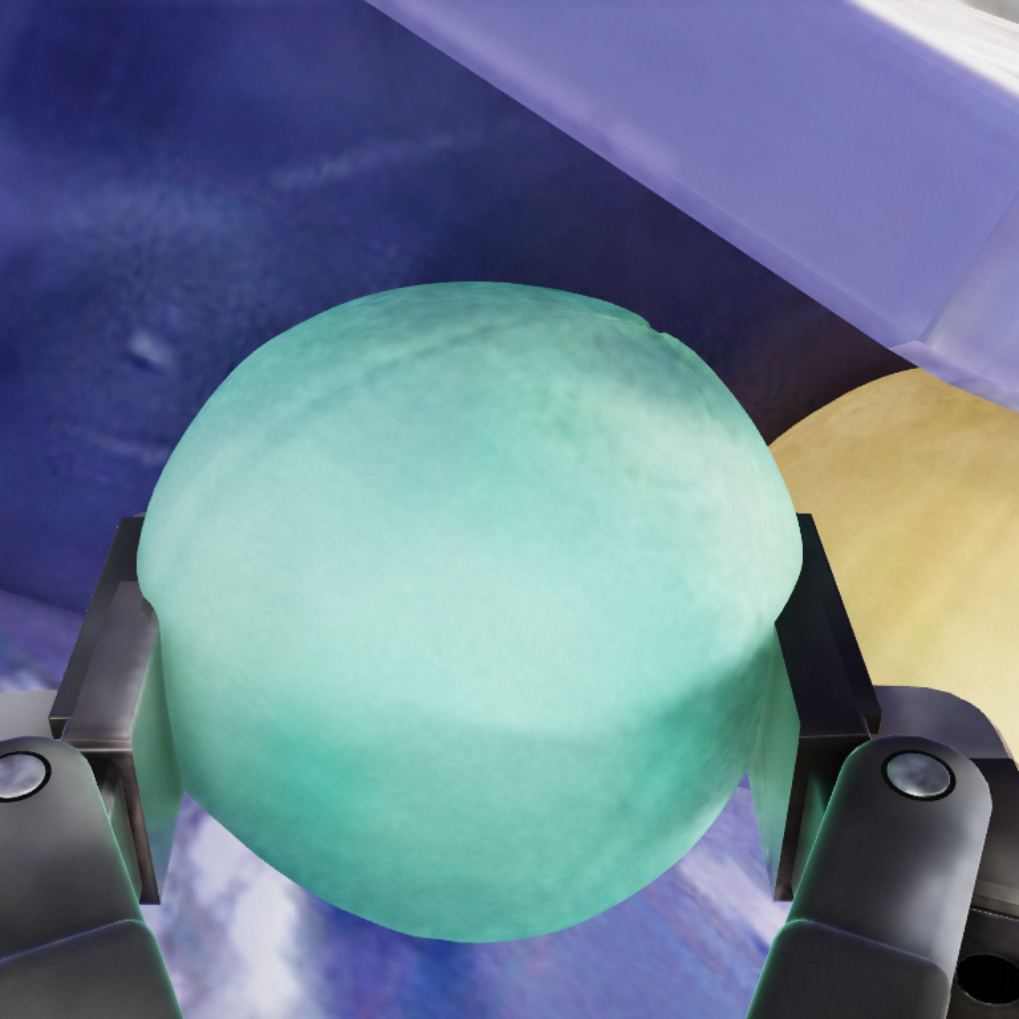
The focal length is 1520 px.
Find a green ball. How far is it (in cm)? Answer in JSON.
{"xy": [423, 556], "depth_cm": 12.9}
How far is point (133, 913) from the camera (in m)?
0.11
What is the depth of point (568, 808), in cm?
13.5
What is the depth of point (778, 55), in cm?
6.1
